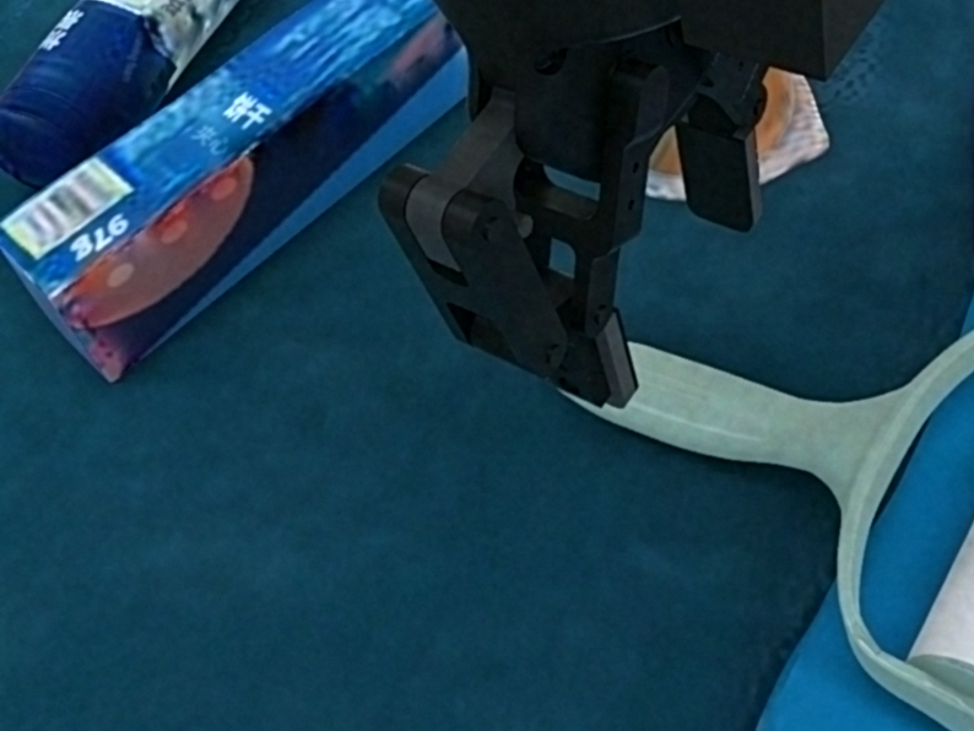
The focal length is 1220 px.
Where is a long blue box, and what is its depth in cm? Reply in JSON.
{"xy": [285, 117], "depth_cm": 44.8}
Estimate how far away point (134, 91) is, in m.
0.501
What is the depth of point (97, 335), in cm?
42.0
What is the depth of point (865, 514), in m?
0.314
